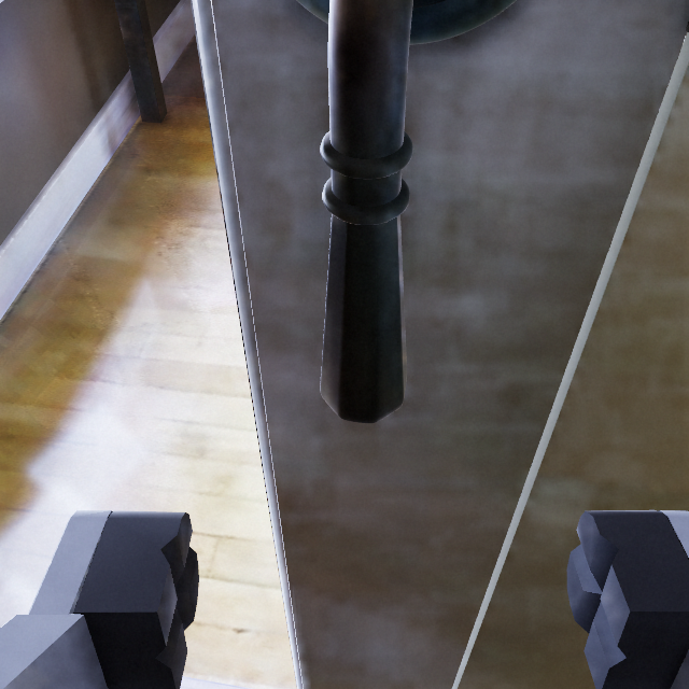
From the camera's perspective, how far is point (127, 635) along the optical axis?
0.267 feet

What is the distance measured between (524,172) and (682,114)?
3.8cm

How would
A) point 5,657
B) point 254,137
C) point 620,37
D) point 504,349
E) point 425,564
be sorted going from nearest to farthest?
point 5,657 < point 620,37 < point 254,137 < point 504,349 < point 425,564

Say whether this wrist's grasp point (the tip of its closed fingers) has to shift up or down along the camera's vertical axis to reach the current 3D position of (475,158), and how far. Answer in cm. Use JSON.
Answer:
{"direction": "up", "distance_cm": 7.5}

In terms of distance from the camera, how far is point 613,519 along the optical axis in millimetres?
90

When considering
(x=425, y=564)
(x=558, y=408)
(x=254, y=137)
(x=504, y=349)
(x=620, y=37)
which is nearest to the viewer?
(x=620, y=37)

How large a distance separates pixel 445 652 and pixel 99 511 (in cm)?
40.0

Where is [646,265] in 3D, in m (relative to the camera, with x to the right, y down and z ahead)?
(0.086, -0.022, 0.201)

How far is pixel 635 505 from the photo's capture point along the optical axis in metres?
0.290

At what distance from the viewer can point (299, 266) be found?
0.223 m

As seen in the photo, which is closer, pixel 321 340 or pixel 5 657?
pixel 5 657

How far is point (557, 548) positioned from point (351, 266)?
237mm

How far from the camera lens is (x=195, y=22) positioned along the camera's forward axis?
183 millimetres

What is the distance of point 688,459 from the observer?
0.263 metres

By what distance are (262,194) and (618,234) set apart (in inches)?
4.06

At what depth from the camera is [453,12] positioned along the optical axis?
0.152 metres

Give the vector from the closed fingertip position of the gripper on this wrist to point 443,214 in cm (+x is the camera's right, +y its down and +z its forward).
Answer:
(2.2, -6.3, 10.0)

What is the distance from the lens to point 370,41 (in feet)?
0.351

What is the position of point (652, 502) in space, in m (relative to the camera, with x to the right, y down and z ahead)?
(0.125, 0.064, 0.287)

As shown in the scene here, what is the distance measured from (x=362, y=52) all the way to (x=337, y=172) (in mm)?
23

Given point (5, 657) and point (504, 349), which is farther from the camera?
point (504, 349)

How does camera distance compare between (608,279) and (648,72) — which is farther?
(608,279)

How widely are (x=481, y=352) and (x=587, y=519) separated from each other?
14.8 centimetres

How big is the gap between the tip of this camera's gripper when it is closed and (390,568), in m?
0.284

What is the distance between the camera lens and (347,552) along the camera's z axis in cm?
36.3

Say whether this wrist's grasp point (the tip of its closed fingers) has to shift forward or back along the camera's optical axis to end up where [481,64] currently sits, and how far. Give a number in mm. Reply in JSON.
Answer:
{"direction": "forward", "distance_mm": 67}

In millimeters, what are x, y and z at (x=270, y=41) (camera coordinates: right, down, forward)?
(-18, -73, 171)
